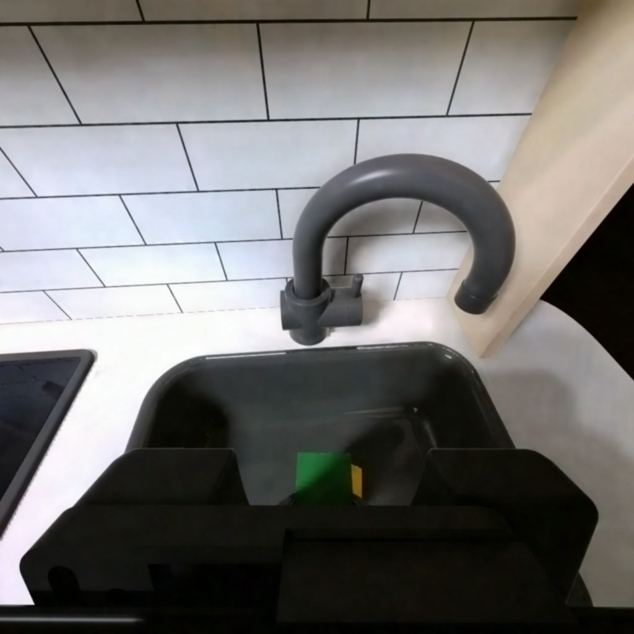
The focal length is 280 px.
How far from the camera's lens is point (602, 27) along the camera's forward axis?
4.73 inches

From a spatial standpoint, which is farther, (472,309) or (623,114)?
(472,309)

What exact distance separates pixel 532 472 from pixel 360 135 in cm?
17.4

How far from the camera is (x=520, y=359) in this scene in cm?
22.2

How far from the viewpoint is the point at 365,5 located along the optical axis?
0.12 m

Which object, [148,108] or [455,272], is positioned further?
[455,272]

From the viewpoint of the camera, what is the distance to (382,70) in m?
0.14

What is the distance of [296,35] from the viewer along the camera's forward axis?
129 mm

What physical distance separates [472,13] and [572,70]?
55 mm

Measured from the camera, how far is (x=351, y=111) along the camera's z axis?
152 millimetres

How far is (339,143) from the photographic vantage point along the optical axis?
16.4 centimetres

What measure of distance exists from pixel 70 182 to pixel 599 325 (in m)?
1.35

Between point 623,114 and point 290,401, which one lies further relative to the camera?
point 290,401

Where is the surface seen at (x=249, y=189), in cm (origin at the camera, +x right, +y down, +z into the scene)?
(-4.3, -8.1, 18.0)

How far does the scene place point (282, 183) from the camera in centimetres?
17.8

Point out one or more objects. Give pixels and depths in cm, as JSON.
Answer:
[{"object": "tap spout", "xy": [446, 175], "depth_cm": 12.4}, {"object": "tap lever", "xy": [358, 305], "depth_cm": 21.0}]

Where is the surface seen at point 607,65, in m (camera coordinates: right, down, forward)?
(0.123, -0.106, 0.119)

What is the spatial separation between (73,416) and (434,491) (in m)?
0.24
